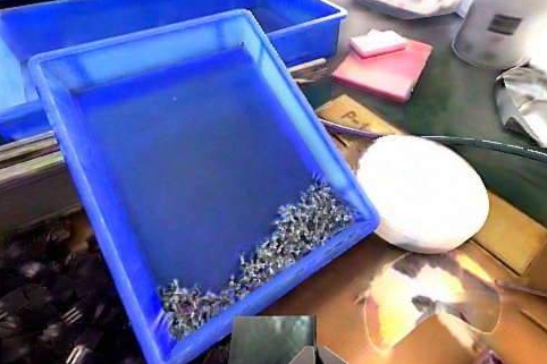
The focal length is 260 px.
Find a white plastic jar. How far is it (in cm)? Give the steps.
Location: (522, 17)
Endpoints: (471, 4), (538, 35)
Size in the image = √((538 − 471)² + (35 − 4)²) = 74 px
Physical size ≈ 9.7 cm
Depth = focal length × physical size / size in the image = 260 × 9.7 / 74 = 34.1 cm
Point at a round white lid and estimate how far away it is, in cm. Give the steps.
Location: (434, 187)
Endpoints: (403, 135), (444, 251)
Size in the image = √((444 − 403)² + (251 − 135)²) = 123 px
Physical size ≈ 10.8 cm
Depth = focal length × physical size / size in the image = 260 × 10.8 / 123 = 22.8 cm
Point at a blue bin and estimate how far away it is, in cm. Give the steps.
Location: (174, 150)
Endpoints: (157, 27), (269, 304)
Size in the image = √((269 − 157)² + (304 − 27)²) = 299 px
Physical size ≈ 21.5 cm
Depth = focal length × physical size / size in the image = 260 × 21.5 / 299 = 18.7 cm
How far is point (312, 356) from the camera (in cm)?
7.2
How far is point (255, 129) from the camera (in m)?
0.225
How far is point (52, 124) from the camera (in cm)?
15.9
